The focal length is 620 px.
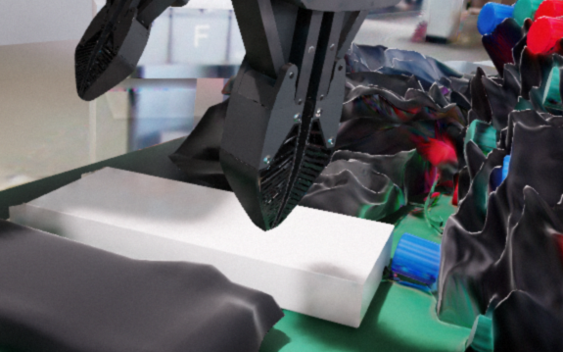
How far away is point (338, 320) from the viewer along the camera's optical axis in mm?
488

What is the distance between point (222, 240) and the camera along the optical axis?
524 millimetres

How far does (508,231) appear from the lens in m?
0.47

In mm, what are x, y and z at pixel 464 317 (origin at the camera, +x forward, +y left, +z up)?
(497, -146, -112)

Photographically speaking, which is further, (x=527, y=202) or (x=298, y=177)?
(x=527, y=202)

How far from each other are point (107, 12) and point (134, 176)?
0.17m

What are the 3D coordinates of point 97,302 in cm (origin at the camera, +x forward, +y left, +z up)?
(42.1, 12.4, -8.5)

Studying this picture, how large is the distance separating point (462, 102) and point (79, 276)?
1.761ft

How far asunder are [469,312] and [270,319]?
0.17 metres

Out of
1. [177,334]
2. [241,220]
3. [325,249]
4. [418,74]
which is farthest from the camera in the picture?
[418,74]

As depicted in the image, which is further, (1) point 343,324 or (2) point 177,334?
(1) point 343,324

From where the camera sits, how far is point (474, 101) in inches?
27.86

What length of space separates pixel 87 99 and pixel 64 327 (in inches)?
10.52

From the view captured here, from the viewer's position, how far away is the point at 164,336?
1.254 ft

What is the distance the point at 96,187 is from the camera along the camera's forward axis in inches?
24.36

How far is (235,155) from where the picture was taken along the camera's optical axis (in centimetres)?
29.6

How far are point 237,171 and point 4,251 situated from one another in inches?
10.63

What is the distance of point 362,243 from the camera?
0.54 m

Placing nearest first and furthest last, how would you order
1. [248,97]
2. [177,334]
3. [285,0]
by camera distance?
[285,0]
[248,97]
[177,334]

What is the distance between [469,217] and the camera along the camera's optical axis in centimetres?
56.0

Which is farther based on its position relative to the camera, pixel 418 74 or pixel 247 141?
pixel 418 74

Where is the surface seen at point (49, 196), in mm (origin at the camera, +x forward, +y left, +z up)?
(589, 219, -19)

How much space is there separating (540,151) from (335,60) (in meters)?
0.26
